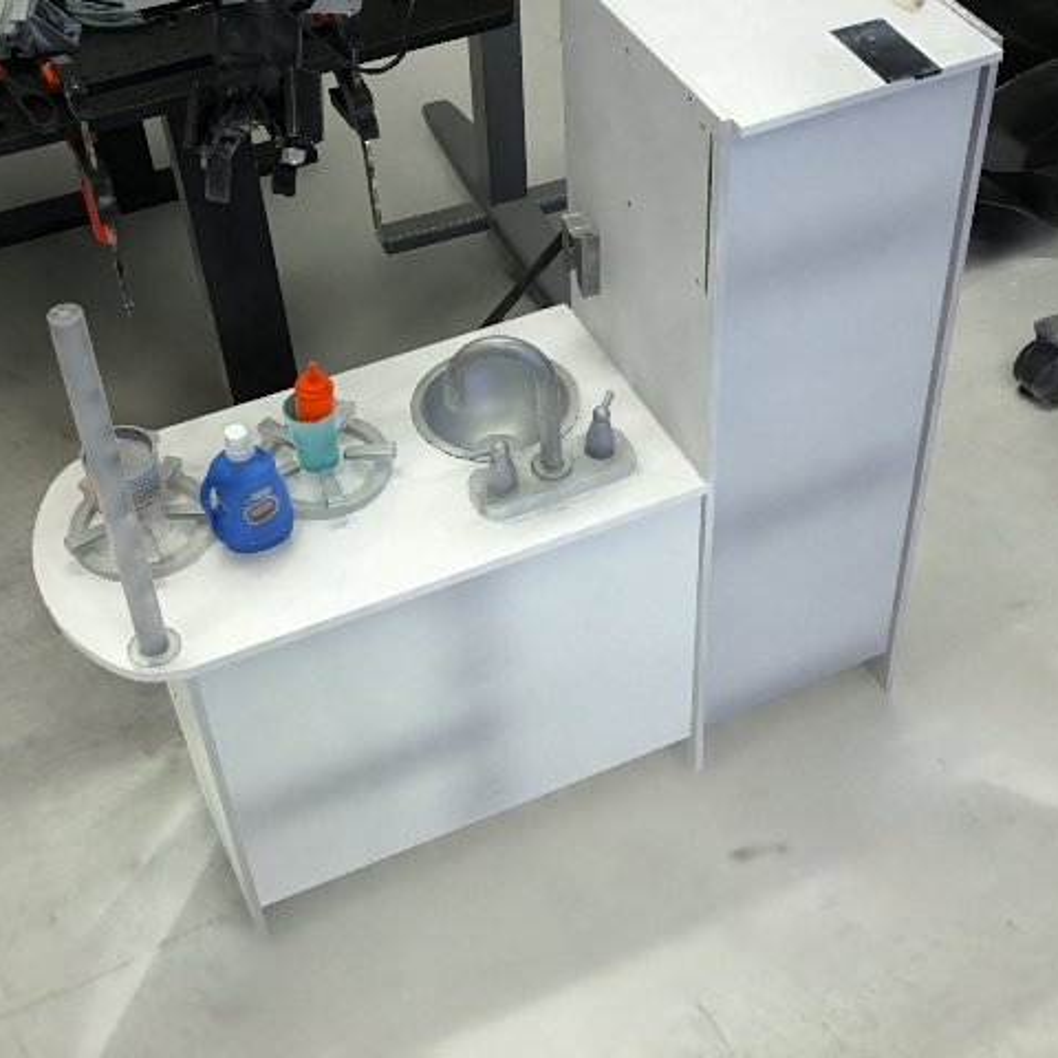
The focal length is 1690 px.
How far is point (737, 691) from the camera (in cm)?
182.0
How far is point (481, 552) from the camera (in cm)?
149.6
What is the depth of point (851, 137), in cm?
136.1
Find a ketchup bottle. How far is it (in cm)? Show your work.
Pixel: (309, 391)
Opposite edges: (310, 363), (317, 420)
Size in the image = sqrt((317 - 310)^2 + (420 - 363)^2) = 57 px
Real size: about 5.2 cm
Depth = focal length * real size / size in the image = 1690 * 5.2 / 57 = 154.2 cm
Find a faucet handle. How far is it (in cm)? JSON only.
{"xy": [499, 481], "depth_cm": 151.3}
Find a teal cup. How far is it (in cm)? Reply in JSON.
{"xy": [311, 452], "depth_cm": 153.1}
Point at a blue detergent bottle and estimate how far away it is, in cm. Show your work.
Pixel: (261, 499)
Opposite edges: (207, 517), (284, 482)
Size in the image = sqrt((284 - 207)^2 + (517 - 482)^2) = 85 px
Real size: about 7.4 cm
Depth = focal length * real size / size in the image = 1690 * 7.4 / 85 = 147.1 cm
